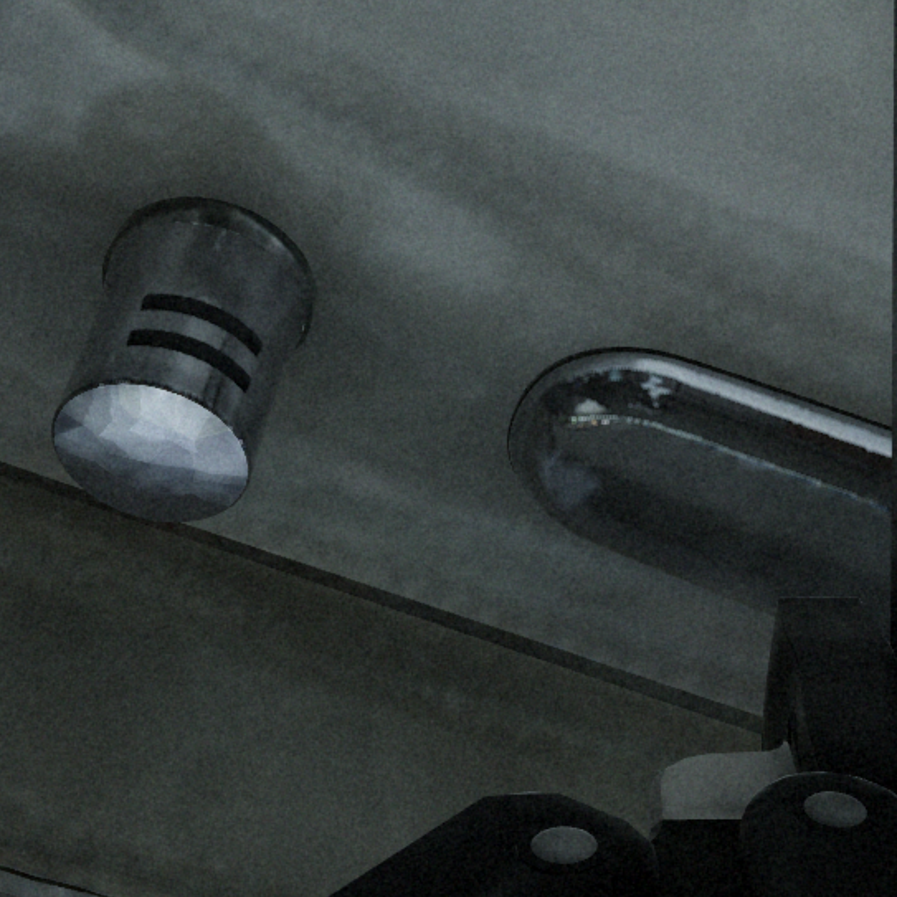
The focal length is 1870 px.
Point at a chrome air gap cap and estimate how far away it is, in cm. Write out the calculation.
Location: (200, 349)
Opposite edges: (133, 515), (236, 204)
Span in the image = sqrt((236 - 133)^2 + (515 - 204)^2) = 328 px
True span: about 6.8 cm
Distance from the camera = focal length * true span / span in the image = 1870 * 6.8 / 328 = 38.8 cm
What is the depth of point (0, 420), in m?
0.436
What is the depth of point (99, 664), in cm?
47.2
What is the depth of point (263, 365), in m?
0.379
